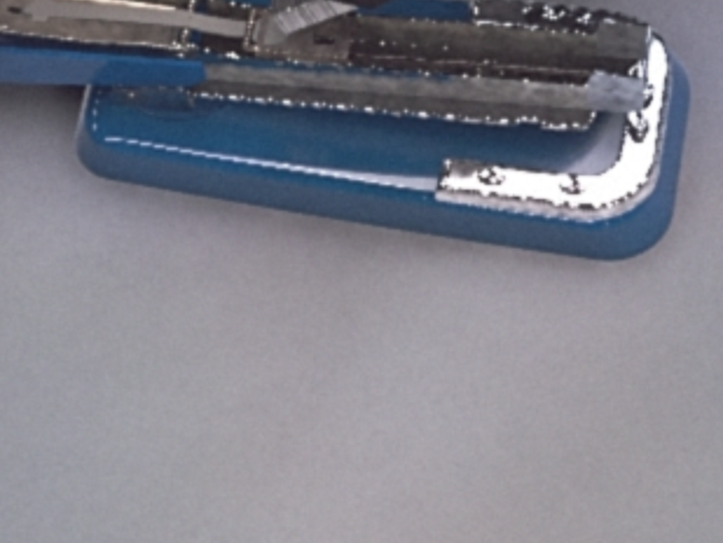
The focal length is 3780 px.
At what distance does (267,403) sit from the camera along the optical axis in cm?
83.2

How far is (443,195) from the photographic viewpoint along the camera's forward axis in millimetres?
840

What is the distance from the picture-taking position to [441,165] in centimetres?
84.3

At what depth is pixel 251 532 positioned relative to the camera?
2.677 feet

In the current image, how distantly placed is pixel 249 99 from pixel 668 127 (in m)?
0.095

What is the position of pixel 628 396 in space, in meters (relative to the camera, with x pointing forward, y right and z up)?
(0.830, 0.059, -0.027)

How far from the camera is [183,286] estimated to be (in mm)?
847

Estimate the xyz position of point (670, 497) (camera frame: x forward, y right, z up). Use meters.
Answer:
(0.817, 0.067, -0.049)

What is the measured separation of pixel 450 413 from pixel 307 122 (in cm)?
7.6

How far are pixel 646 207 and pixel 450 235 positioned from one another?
4.5cm

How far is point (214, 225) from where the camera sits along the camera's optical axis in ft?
2.804

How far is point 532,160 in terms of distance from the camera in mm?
846

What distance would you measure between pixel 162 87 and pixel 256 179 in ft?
0.096

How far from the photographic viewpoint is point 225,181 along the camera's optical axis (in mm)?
851
